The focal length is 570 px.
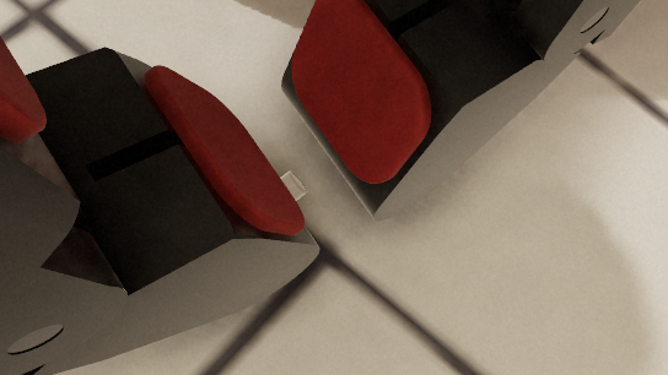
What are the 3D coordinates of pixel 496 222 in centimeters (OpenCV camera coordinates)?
(4.4, 0.9, 14.9)

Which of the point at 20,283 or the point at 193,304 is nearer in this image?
the point at 20,283

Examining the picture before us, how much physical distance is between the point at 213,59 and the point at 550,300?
0.112 meters

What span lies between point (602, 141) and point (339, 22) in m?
0.093

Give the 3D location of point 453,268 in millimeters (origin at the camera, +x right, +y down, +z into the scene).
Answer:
(31, 21, 144)

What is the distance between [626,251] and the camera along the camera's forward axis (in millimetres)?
146

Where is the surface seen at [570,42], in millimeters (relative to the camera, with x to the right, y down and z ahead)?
(41, -25, 96)

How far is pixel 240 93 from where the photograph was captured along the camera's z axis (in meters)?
0.161

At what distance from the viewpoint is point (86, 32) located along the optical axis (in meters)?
0.167

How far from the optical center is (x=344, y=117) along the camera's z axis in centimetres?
11.8

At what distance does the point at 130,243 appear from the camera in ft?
0.280

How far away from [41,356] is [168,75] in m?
0.049

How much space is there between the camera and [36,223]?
0.052 metres

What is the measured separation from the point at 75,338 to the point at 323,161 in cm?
8.5

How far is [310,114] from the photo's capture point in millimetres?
127

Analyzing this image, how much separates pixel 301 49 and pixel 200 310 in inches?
2.19

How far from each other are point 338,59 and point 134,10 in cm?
8.1

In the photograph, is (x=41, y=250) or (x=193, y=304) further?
(x=193, y=304)

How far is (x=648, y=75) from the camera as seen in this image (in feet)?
0.550

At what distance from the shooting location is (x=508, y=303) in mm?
141
